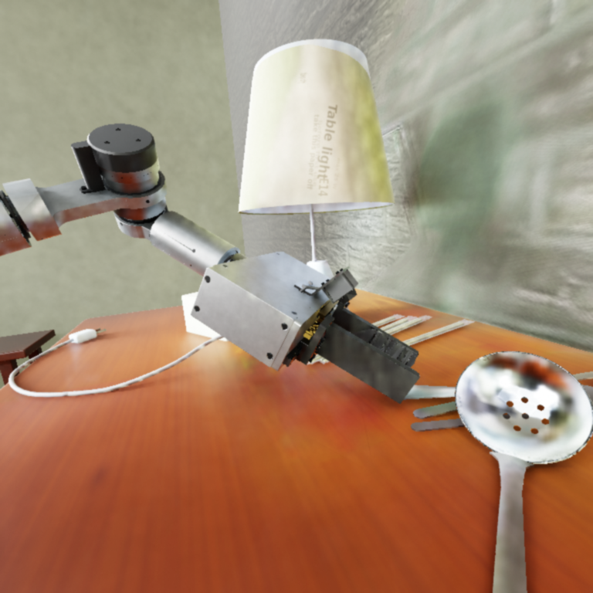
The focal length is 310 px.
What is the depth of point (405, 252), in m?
0.603
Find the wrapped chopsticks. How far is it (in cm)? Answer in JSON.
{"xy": [432, 334], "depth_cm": 39.3}
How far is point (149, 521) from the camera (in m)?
0.164
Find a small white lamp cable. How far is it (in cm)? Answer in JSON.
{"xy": [86, 336], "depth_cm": 48.3}
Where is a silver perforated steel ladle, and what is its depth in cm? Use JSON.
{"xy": [535, 376], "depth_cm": 21.3}
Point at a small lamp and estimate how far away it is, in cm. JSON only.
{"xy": [301, 93], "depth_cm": 32.9}
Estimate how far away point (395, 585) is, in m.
0.126
